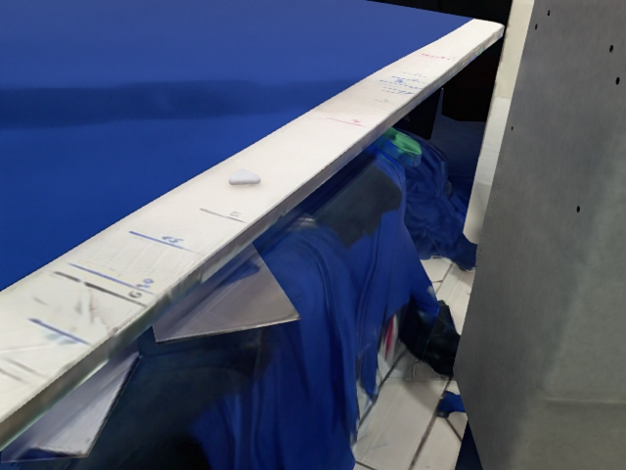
- Is the surface at (593, 156) or the white chalk near (245, 174) the nearer one?
= surface at (593, 156)
- What's the camera depth reading for the surface at (176, 23) (centimetres)? Roughly is fine. Just the number.
= 107
- Is the surface at (454, 24) or the surface at (610, 221) the nearer one?
= surface at (610, 221)
- Please compute the straight-line distance between the surface at (610, 221) and the white chalk near (245, 174). Report lengths in centimetres. Roughly is fine. Just the number.
= 30
- Tell me the distance between the surface at (454, 24) and the surface at (521, 285). Report lengths in centimetres. Roughly is fine. Just the number.
= 91
- the surface at (548, 281) further than 29 cm from cam
Yes or no?
= Yes
- Which is further into the scene, the surface at (521, 285) or the surface at (603, 216)?
= surface at (521, 285)
